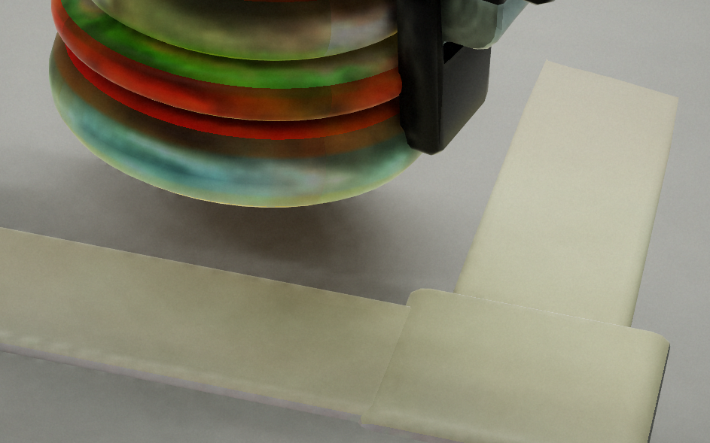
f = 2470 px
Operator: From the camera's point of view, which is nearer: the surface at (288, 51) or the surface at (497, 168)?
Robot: surface at (288, 51)
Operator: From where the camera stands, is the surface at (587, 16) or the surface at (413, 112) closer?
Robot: surface at (413, 112)
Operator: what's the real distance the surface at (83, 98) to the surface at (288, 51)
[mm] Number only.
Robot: 43
